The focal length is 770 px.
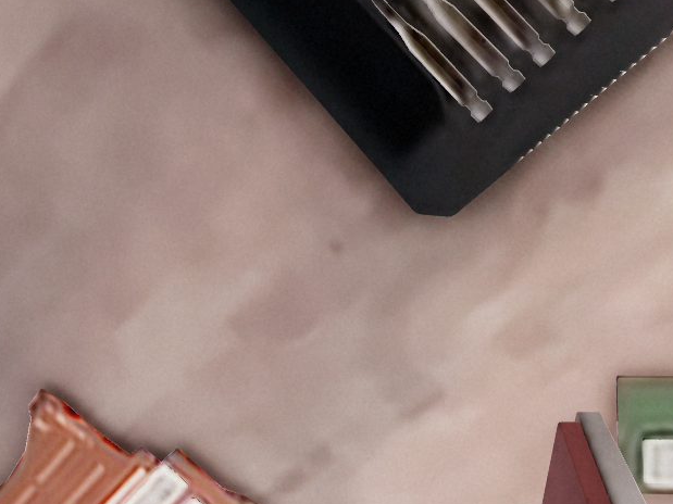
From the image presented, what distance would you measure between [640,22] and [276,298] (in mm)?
95

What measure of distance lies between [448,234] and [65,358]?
0.334 feet

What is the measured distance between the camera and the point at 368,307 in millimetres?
174

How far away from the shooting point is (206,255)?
0.178 metres

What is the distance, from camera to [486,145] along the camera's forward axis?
0.143 meters

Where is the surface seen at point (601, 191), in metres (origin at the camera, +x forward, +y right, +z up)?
(0.156, 0.054, 0.012)

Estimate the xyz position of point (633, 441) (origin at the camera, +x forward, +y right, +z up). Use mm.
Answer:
(171, 66, -42)

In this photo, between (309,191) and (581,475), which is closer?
(581,475)

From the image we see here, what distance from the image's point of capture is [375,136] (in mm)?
147

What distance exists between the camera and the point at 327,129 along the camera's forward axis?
16.3cm

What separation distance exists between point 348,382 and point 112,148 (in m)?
0.076

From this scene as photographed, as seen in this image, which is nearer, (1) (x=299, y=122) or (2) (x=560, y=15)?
(2) (x=560, y=15)

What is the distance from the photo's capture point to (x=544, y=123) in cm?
13.9

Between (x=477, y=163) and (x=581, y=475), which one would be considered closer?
(x=581, y=475)

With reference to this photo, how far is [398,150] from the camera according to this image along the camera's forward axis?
0.147 metres

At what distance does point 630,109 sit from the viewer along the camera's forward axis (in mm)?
150

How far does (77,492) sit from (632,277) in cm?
15.0

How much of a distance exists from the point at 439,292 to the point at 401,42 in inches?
2.22

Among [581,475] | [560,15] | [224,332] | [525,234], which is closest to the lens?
[581,475]

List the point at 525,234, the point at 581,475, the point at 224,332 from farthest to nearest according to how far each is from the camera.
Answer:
the point at 224,332 → the point at 525,234 → the point at 581,475

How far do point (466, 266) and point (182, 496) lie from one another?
9.6cm

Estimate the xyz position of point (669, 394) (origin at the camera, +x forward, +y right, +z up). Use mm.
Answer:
(166, 72, -31)

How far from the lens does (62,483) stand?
8.04 inches
